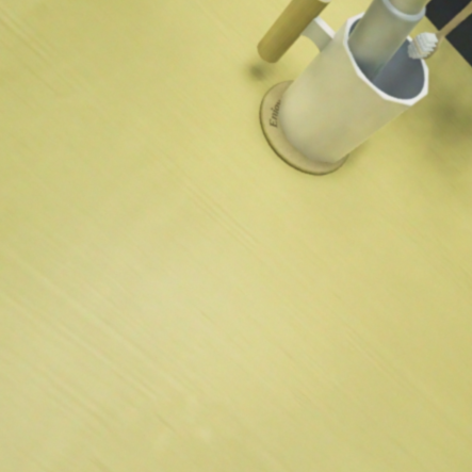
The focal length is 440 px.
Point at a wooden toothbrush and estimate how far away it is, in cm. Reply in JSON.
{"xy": [433, 41], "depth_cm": 32.3}
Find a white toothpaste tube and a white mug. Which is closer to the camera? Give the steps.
White toothpaste tube: pixel (384, 37), depth ≈ 29.5 cm
White mug: pixel (341, 104), depth ≈ 34.2 cm
Compare the depths: 29.5 < 34.2
Answer: white toothpaste tube
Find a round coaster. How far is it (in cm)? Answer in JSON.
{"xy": [267, 102], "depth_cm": 40.5}
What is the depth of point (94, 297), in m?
0.283
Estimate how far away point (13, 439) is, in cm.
23.9
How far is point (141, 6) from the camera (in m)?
0.380
